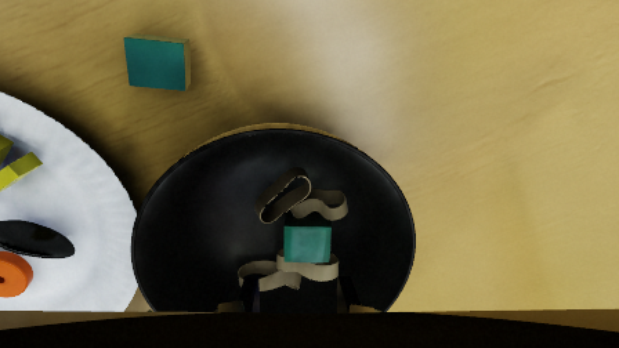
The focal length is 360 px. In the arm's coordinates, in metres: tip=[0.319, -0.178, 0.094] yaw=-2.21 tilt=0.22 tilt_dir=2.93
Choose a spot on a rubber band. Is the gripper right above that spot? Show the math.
Rubber band: at (307, 206)
Spot straight below the gripper: (284, 208)
Error right in the image ≈ 0.016 m
Error up in the image ≈ 0.009 m
Image right, in the arm's axes = (cos(yaw), sin(yaw)) = (cos(-2.21), sin(-2.21)) = (-0.597, -0.803)
Image up, in the arm's axes = (-sin(yaw), cos(yaw)) = (0.803, -0.597)
Move = error right · image right + error up · image up = 0.016 · (-0.597, -0.803) + 0.009 · (0.803, -0.597) = (-0.002, -0.018) m
Goal = tip + move = (0.319, -0.178) + (-0.002, -0.018) = (0.317, -0.196) m
Length of the move = √((-0.002)² + (-0.018)²) = 0.018 m
Lined up (within 0.02 m)? 0.018 < 0.02, so yes
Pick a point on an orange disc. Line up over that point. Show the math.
Orange disc: at (4, 282)
Spot straight below the gripper: (284, 208)
Error right in the image ≈ -0.209 m
Error up in the image ≈ -0.046 m
Image right, in the arm's axes = (cos(yaw), sin(yaw)) = (cos(-2.21), sin(-2.21)) = (-0.597, -0.803)
Image up, in the arm's axes = (-sin(yaw), cos(yaw)) = (0.803, -0.597)
Move = error right · image right + error up · image up = -0.209 · (-0.597, -0.803) + (-0.046) · (0.803, -0.597) = (0.088, 0.195) m
Goal = tip + move = (0.319, -0.178) + (0.088, 0.195) = (0.407, 0.017) m
Length of the move = √(0.088² + 0.195²) = 0.214 m
Lined up before the move (within 0.02 m)? 0.214 ≥ 0.02, so no
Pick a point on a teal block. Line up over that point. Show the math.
Teal block: at (312, 247)
Spot straight below the gripper: (284, 208)
Error right in the image ≈ 0.019 m
Error up in the image ≈ -0.020 m
Image right, in the arm's axes = (cos(yaw), sin(yaw)) = (cos(-2.21), sin(-2.21)) = (-0.597, -0.803)
Image up, in the arm's axes = (-sin(yaw), cos(yaw)) = (0.803, -0.597)
Move = error right · image right + error up · image up = 0.019 · (-0.597, -0.803) + (-0.020) · (0.803, -0.597) = (-0.027, -0.003) m
Goal = tip + move = (0.319, -0.178) + (-0.027, -0.003) = (0.292, -0.181) m
Length of the move = √((-0.027)² + (-0.003)²) = 0.027 m
Lined up before the move (within 0.02 m)? 0.027 ≥ 0.02, so no
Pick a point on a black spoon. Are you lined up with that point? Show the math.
Black spoon: at (29, 243)
Spot straight below the gripper: (284, 208)
Error right in the image ≈ -0.179 m
Error up in the image ≈ -0.011 m
Image right, in the arm's axes = (cos(yaw), sin(yaw)) = (cos(-2.21), sin(-2.21)) = (-0.597, -0.803)
Image up, in the arm's axes = (-sin(yaw), cos(yaw)) = (0.803, -0.597)
Move = error right · image right + error up · image up = -0.179 · (-0.597, -0.803) + (-0.011) · (0.803, -0.597) = (0.098, 0.150) m
Goal = tip + move = (0.319, -0.178) + (0.098, 0.150) = (0.417, -0.028) m
Length of the move = √(0.098² + 0.150²) = 0.179 m
Lined up (within 0.02 m)? 0.179 ≥ 0.02, so no
